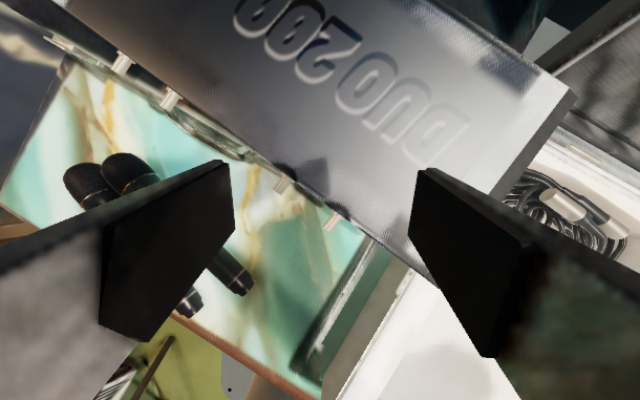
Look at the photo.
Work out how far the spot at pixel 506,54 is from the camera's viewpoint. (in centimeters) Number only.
17.1
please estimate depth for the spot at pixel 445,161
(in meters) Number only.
0.181
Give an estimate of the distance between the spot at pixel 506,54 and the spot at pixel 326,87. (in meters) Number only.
0.141
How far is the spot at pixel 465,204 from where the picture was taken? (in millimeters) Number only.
57
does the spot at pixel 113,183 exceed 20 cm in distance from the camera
Yes.
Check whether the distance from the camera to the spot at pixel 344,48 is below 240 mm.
Yes.
